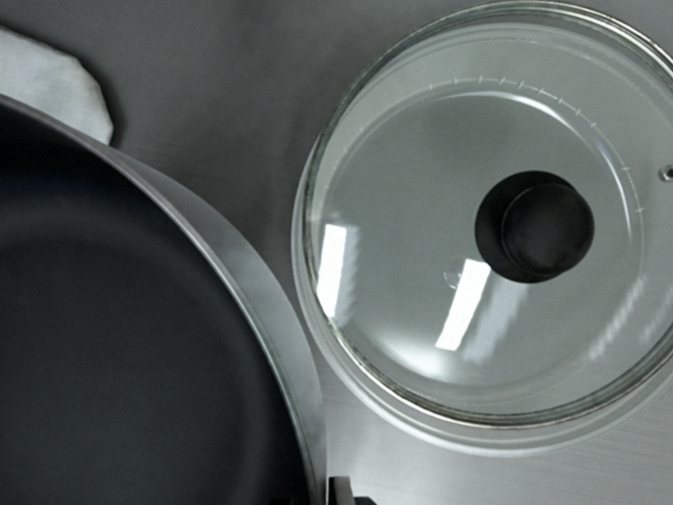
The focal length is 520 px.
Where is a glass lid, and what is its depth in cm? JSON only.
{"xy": [477, 168], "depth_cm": 27.3}
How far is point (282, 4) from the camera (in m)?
0.361
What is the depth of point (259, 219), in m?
0.365
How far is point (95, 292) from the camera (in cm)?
23.2
